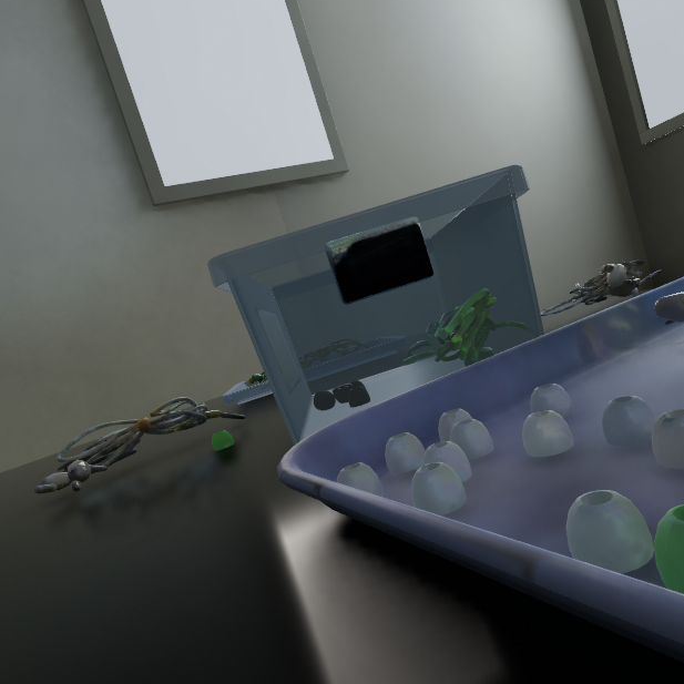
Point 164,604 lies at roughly 111 millimetres from the camera.
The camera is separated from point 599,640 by 60 millimetres.
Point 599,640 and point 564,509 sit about 31 millimetres from each other.
